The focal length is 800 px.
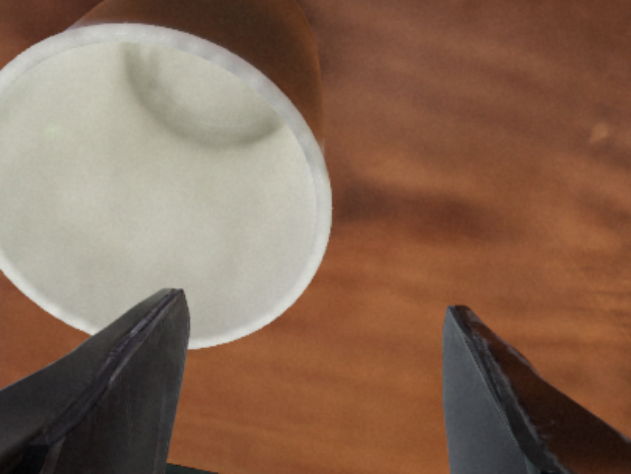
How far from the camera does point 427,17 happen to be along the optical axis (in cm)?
27.2

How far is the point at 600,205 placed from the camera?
0.307 meters

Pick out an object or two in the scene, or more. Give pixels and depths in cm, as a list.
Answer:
- dark green cup (172, 113): 28.6 cm

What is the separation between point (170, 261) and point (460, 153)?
123 millimetres

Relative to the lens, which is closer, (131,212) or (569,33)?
(131,212)

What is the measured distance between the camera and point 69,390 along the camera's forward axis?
0.326 ft

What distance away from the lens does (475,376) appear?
0.387ft

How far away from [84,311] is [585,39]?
0.188 metres

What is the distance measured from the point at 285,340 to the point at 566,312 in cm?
12.1

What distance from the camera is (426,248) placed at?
32.1cm

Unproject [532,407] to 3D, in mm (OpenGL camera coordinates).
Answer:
(27, -21, -99)

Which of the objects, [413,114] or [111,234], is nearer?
[111,234]

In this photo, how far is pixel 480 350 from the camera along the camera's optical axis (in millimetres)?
124

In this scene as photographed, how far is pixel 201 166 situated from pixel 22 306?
0.125 metres

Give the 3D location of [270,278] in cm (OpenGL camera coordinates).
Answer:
(-1.2, -1.1, -20.9)

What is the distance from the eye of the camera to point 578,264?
1.054 ft

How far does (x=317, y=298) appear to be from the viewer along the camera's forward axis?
0.337 meters

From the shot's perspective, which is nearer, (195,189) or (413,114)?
(195,189)
